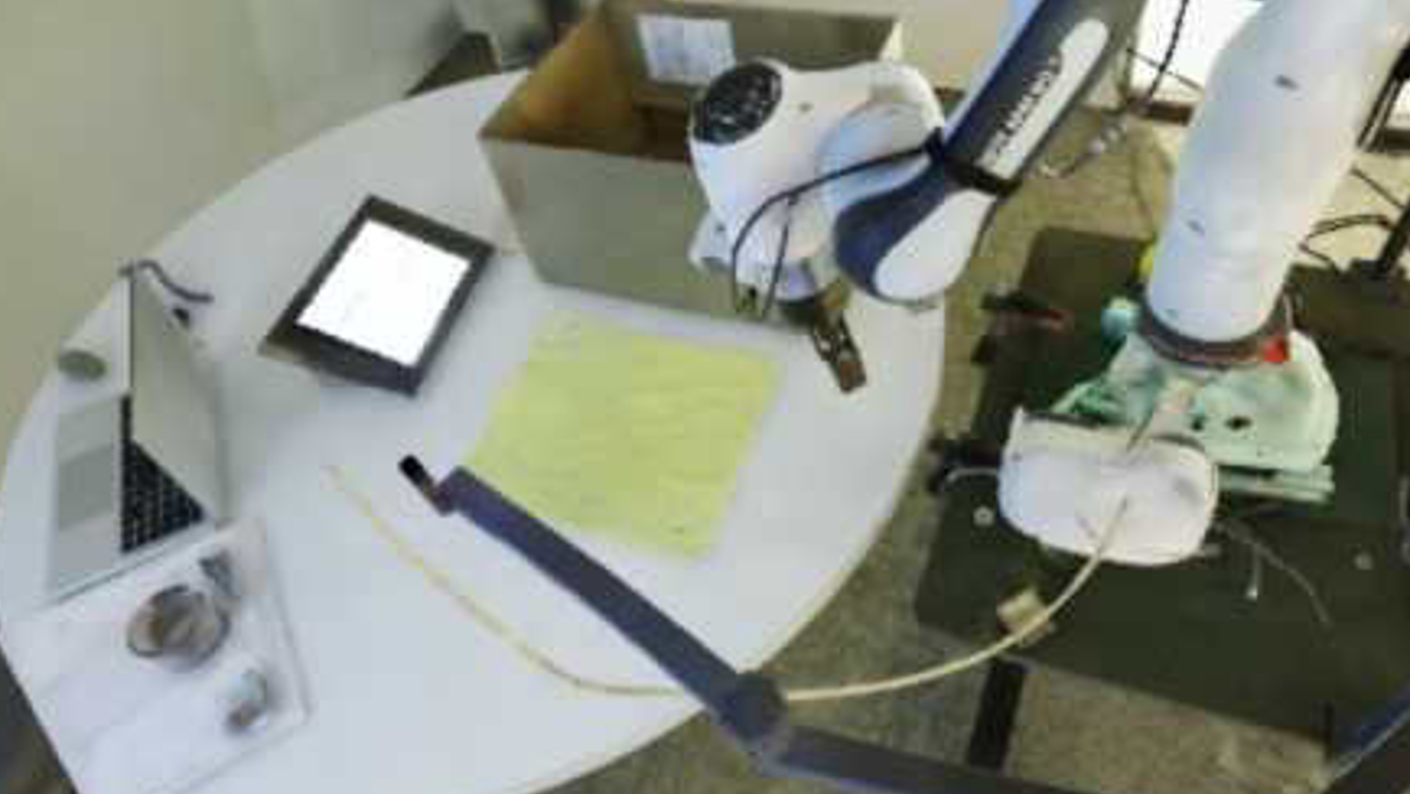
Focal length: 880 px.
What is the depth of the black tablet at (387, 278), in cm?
135.6
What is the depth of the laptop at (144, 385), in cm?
118.2
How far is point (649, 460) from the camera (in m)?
1.102
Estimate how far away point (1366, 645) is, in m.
0.812
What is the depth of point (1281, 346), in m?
0.799
